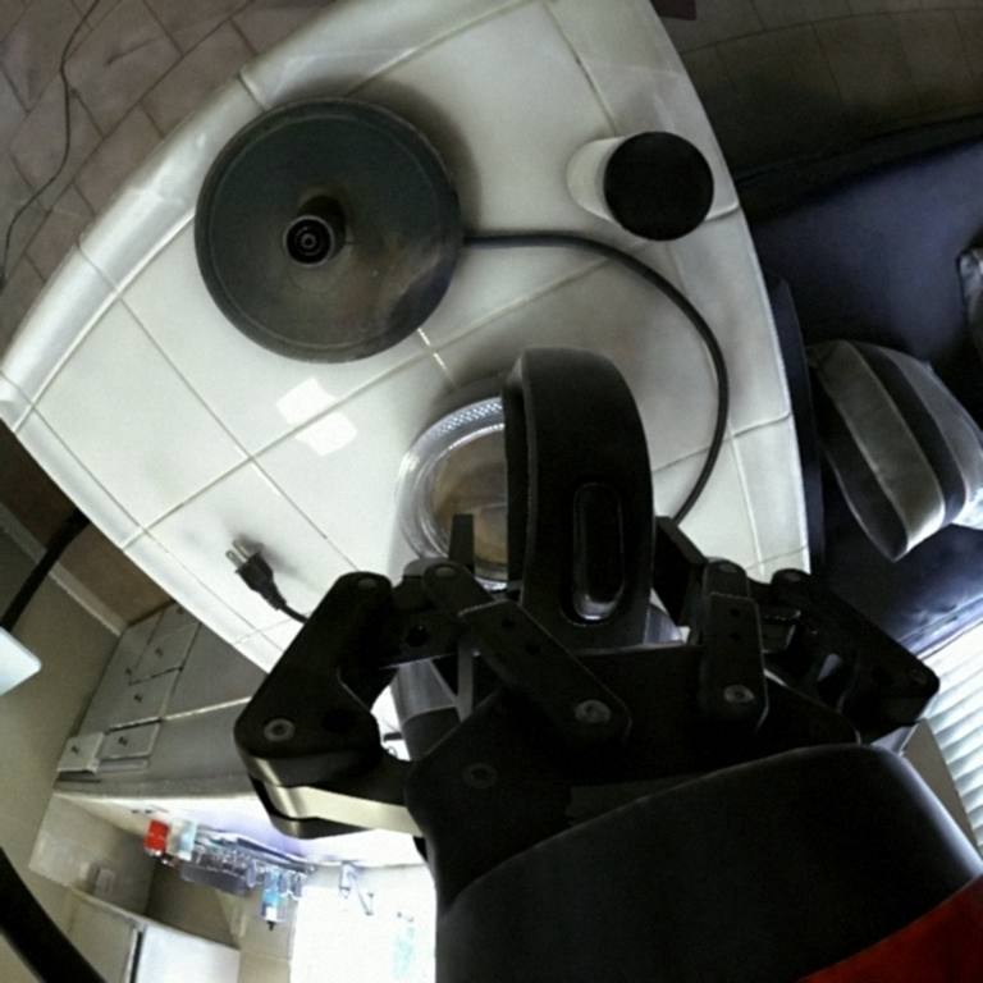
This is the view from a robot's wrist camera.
Query: what in-plane offset gets the end effector aligned with the black power cord at (510, 239) in the wrist cam view
Result: left 0.9 centimeters; up 11.3 centimeters
Query: I need the distance from the fingertips to the point at (118, 520).
Result: 41.2 centimeters
Query: Tell me how far the end effector's fingertips are from the point at (529, 149).
Result: 20.2 centimeters
Query: How big is the sideways gap from the hand to the point at (131, 453), and which way?
Result: left 30.3 centimeters
